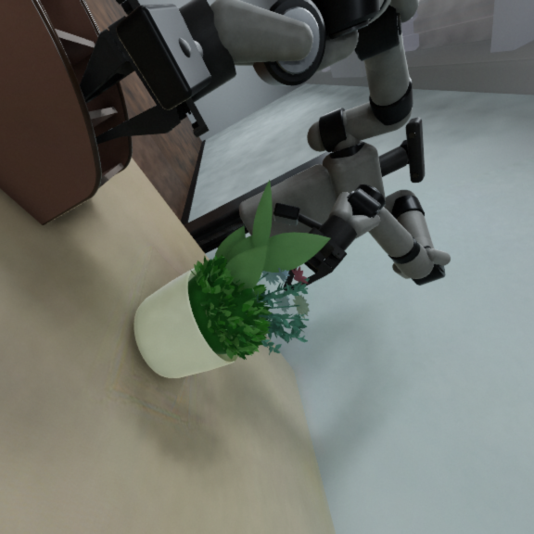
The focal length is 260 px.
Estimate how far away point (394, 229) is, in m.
0.523
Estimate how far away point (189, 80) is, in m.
0.147
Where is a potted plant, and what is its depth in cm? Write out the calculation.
Position in the image: (208, 329)
Edges: (166, 377), (315, 234)
Size in pixels = sqrt((315 - 166)^2 + (377 - 234)^2) = 207 px
Actual size ≈ 22.8 cm
Distance from the camera = focal length * actual size / size in pixels = 260 * 22.8 / 207 = 28.6 cm
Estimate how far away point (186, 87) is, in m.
0.145
